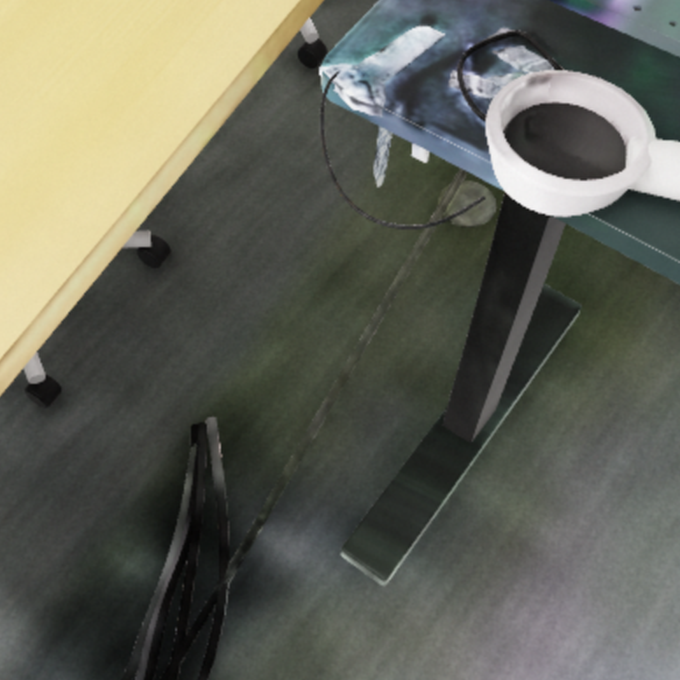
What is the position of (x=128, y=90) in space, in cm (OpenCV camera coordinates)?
(-15.2, -17.9, 69.4)

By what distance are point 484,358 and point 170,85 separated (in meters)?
0.75

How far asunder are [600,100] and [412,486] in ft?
3.27

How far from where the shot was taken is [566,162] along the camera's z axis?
0.59 m

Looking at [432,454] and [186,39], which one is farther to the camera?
[432,454]

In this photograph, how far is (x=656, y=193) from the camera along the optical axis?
587 mm

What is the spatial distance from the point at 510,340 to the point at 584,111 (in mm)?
705

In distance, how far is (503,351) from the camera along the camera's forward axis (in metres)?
1.30

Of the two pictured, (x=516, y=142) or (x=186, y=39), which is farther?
(x=186, y=39)

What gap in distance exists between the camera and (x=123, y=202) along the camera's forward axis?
644 millimetres

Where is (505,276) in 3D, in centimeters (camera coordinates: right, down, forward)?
(19.7, -7.6, 116.7)

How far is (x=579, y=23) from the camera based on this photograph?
672mm

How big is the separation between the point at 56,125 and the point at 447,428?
1019mm

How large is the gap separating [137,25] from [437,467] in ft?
3.21

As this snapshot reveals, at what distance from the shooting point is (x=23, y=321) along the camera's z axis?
597mm

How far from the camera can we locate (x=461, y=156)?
0.62 m

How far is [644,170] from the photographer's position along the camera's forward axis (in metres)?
0.57

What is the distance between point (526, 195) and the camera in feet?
1.90

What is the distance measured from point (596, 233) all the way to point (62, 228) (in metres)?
0.34

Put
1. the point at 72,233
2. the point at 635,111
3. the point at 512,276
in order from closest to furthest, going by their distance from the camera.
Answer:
the point at 635,111, the point at 72,233, the point at 512,276

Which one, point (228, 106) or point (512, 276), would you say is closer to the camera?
point (228, 106)

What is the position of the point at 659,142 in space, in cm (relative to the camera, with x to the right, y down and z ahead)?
(18.7, -11.5, 57.9)

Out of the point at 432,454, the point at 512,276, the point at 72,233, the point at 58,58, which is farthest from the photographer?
the point at 432,454
